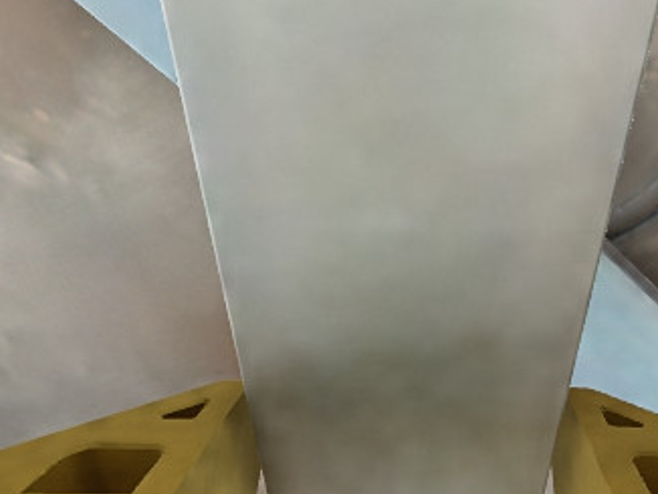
The distance from the camera to the surface at column 340, row 434 is eight centimetres.
The distance from the camera to the surface at column 582, row 291 comes out to six centimetres.
From the surface at column 325, row 253 to the surface at column 564, row 45 it is three centimetres.
The depth at the surface at column 481, row 228 is six centimetres.
The segment joining the surface at column 327, row 317 and the surface at column 340, row 434 has a length of two centimetres.
The z-distance from the camera to the surface at column 564, row 45 is five centimetres.
The vector from the surface at column 481, row 228 to the surface at column 309, row 216 has a length of two centimetres.
